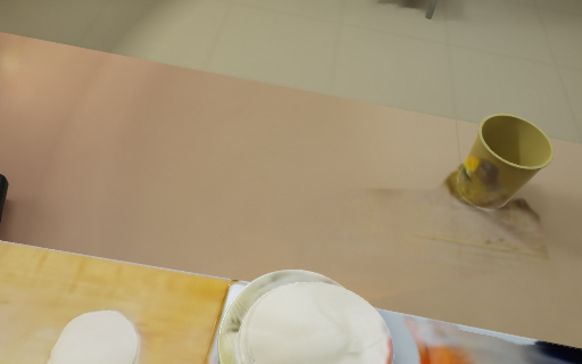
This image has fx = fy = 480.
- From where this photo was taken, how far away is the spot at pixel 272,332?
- 25.7 inches
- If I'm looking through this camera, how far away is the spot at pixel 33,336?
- 25.7 inches
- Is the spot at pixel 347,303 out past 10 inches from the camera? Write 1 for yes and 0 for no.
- 1
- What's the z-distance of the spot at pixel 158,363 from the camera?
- 25.6 inches
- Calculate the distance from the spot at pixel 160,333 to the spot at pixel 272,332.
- 6.2 inches
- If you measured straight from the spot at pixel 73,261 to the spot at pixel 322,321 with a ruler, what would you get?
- 15.1 inches
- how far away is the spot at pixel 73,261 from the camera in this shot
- 28.6 inches
